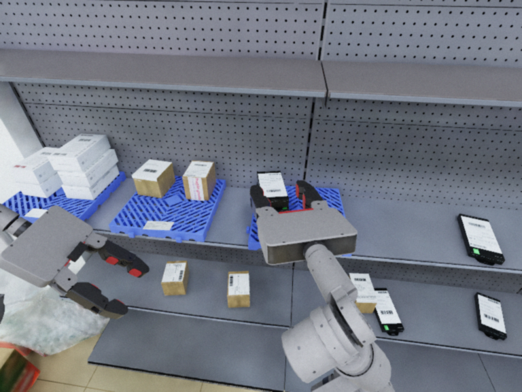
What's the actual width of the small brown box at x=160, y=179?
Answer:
Approximately 15.6 centimeters.
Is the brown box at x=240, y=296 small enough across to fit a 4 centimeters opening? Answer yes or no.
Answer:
No.
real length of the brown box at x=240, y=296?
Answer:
Approximately 14.1 centimeters.
